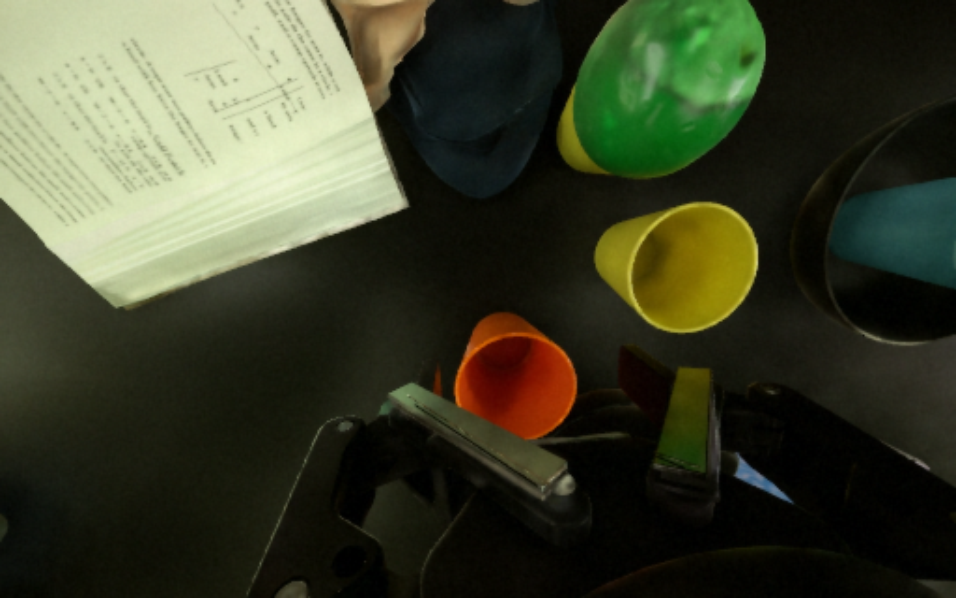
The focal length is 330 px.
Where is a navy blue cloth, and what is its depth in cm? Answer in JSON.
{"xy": [493, 111], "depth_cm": 22.4}
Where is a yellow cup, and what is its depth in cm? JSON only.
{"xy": [686, 268], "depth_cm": 24.4}
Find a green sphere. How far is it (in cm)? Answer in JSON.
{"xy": [691, 79], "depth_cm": 12.9}
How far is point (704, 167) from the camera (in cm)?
26.0
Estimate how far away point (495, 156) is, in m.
0.23
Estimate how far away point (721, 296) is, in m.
0.21
